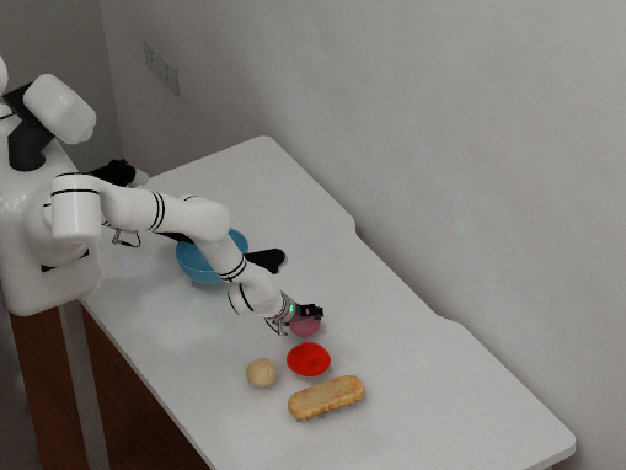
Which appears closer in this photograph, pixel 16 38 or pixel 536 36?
pixel 536 36

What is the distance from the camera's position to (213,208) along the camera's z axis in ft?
10.907

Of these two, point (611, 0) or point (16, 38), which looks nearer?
point (611, 0)

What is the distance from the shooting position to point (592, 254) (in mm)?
3295

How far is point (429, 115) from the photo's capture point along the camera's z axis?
11.988 feet

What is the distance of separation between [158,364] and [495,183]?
0.778 meters

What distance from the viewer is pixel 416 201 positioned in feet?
12.625

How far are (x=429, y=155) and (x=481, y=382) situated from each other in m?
0.447

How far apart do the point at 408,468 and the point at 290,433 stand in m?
0.242

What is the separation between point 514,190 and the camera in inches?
136.24

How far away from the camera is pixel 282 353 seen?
379.9cm

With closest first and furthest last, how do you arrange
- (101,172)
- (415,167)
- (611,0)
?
(611,0), (415,167), (101,172)

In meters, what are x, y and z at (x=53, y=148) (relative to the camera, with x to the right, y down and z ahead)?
(-0.461, -0.154, 3.431)

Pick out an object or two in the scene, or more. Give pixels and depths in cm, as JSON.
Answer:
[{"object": "bread", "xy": [306, 410], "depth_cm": 362.4}, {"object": "red pear shaped fruit", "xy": [299, 358], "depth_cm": 370.3}, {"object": "beige round food", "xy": [258, 370], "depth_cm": 369.3}]

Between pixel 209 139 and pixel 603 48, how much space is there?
190.5cm

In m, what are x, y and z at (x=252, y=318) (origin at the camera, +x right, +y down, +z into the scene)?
(-0.121, 0.167, 3.890)

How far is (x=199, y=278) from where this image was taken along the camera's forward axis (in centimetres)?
392.5

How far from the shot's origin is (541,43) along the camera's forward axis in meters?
3.189
